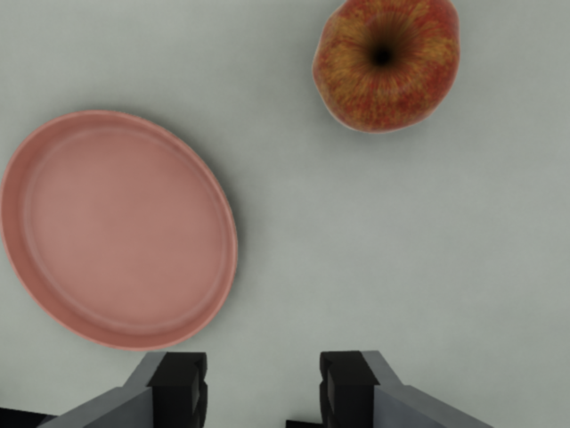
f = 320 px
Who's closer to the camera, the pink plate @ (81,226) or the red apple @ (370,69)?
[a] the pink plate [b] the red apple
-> b
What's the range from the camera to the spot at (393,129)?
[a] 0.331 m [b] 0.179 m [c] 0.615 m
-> b
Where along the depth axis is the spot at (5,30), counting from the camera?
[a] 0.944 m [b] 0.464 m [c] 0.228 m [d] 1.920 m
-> c
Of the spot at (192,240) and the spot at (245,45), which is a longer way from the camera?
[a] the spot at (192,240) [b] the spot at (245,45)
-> a
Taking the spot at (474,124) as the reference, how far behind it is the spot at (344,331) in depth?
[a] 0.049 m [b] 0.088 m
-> a
